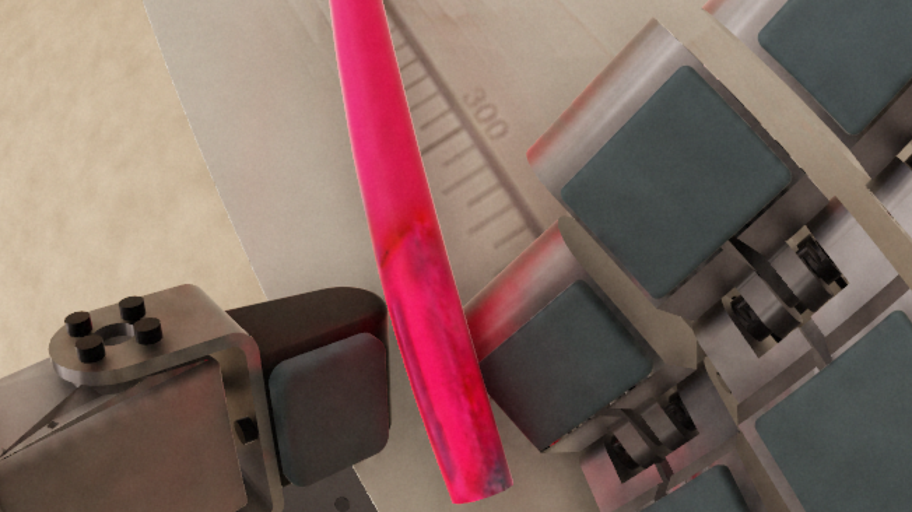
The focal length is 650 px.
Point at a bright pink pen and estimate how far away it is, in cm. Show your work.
Pixel: (407, 228)
Edge pixels: (363, 206), (429, 188)
Apparent size = √((429 − 363)² + (206 − 188)²) = 68 px
True size ≈ 1.0 cm
Distance from the camera = focal length × true size ÷ apparent size = 650 × 1.0 ÷ 68 = 9.6 cm
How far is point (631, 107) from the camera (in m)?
0.073
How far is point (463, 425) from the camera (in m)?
0.086
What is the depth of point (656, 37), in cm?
7.0
